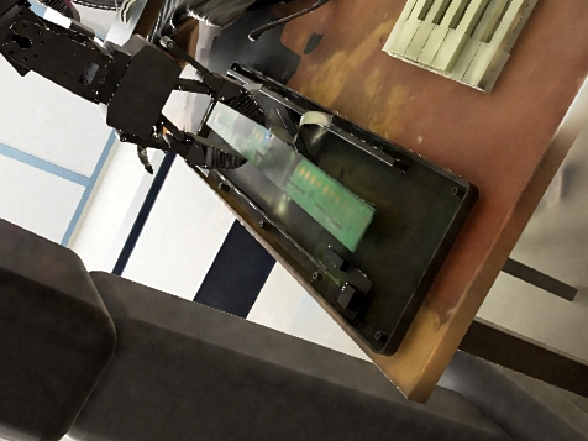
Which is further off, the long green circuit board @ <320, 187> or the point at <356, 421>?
point at <356, 421>
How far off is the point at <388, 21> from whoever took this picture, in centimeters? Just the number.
75.2
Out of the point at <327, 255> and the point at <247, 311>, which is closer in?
point at <327, 255>
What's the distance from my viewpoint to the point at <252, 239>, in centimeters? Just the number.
167.7
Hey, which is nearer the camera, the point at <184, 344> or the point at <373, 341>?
point at <373, 341>
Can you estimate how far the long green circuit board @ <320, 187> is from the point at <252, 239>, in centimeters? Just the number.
97.4
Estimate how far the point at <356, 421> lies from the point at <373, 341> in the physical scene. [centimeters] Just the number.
41.3
